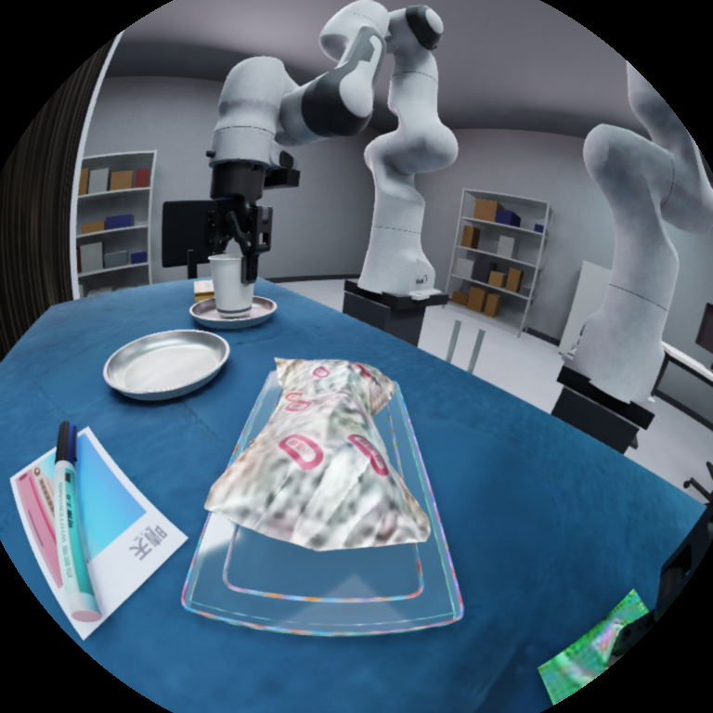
how far away is the plate at (165, 357) from the camera in this shot
No need to be exact.
Answer:
25 centimetres
distance from camera to the marker at (65, 469)? No need to be exact.
Answer:
9 centimetres
What's the distance to the snack bag at (330, 460) from the camera position? No need to be exact.
Answer:
10 centimetres
The white cup at (236, 303) is how far from the camera? No need to be exact.
Answer:
36 centimetres
